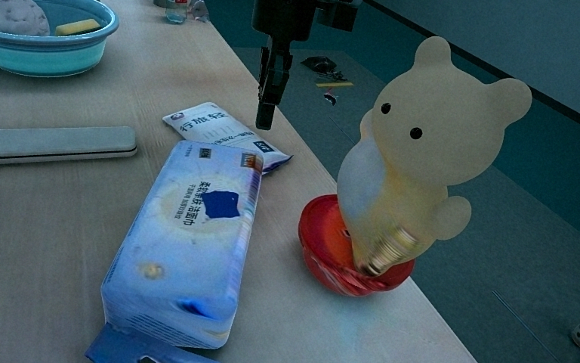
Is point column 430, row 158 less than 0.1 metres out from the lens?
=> No
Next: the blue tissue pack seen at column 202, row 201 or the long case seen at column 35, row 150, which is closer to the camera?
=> The blue tissue pack
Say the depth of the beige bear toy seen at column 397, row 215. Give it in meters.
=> 0.255 metres
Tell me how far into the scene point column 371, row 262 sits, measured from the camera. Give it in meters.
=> 0.289 metres
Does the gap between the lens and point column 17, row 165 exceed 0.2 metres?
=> Yes
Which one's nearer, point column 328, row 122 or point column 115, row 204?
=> Point column 115, row 204
